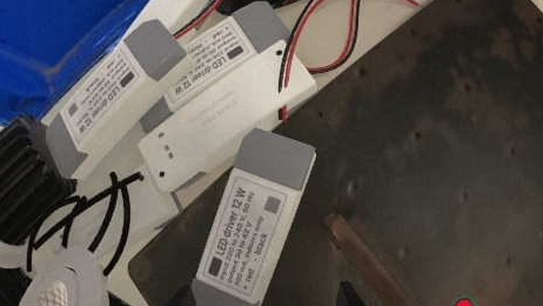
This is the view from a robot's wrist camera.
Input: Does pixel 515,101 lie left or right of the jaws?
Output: Right.
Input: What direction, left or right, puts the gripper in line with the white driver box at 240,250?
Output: Left.
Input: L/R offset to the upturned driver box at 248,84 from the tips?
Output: 0.9 cm left.
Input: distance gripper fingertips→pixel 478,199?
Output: 11.2 cm.
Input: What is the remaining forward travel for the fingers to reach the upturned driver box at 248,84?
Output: 7.9 cm.
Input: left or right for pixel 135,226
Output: Left.
